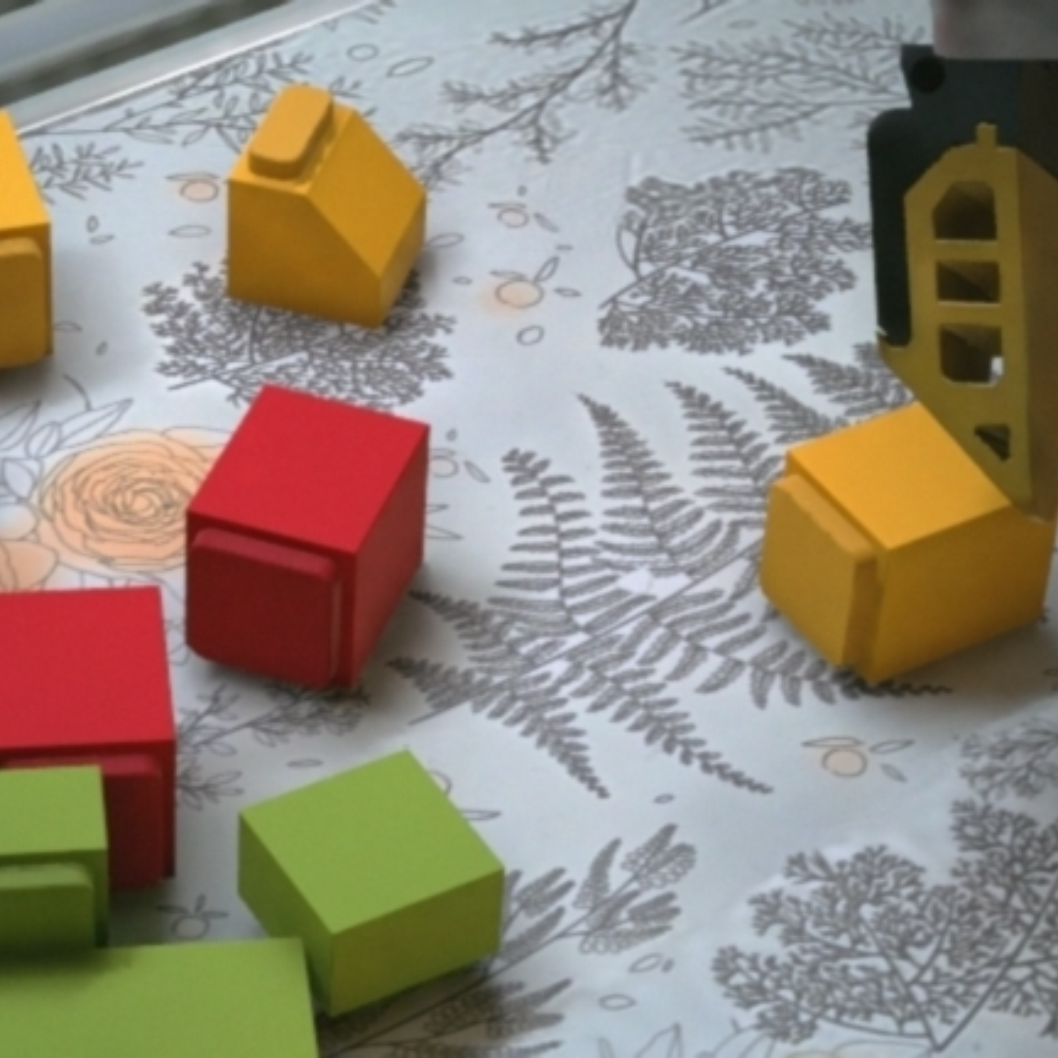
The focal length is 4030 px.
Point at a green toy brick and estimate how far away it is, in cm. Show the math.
Location: (402, 880)
Endpoints: (262, 926), (482, 839)
Size in the image = sqrt((482 - 262)**2 + (926 - 839)**2) = 237 px
Actual size ~ 3.9 cm
Depth = focal length * actual size / size in the image = 4030 * 3.9 / 237 = 66.3 cm
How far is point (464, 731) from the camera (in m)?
0.701
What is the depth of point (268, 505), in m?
0.696
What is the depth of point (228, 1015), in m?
0.627
